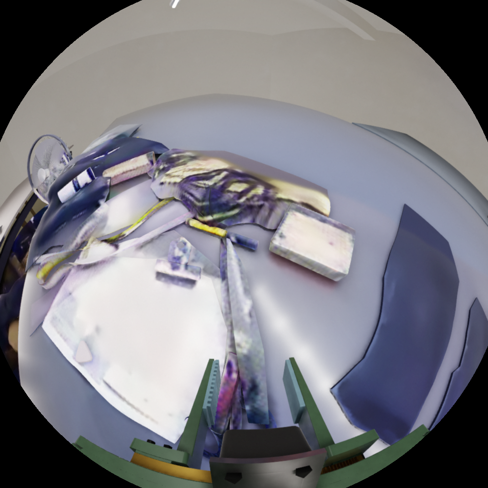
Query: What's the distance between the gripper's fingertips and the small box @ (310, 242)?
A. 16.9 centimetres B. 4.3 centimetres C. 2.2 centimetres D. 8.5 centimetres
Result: A.
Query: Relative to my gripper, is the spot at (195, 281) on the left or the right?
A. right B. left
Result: B.
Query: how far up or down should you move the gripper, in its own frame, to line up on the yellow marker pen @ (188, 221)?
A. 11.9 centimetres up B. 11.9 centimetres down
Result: A.
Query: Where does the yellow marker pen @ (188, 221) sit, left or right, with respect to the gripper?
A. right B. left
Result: B.
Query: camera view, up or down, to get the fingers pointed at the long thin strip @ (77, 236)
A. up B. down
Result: A.
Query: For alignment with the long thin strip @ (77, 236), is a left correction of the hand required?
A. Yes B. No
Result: A.
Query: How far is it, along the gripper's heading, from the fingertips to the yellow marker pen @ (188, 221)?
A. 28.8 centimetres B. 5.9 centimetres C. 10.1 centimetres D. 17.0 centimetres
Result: D.
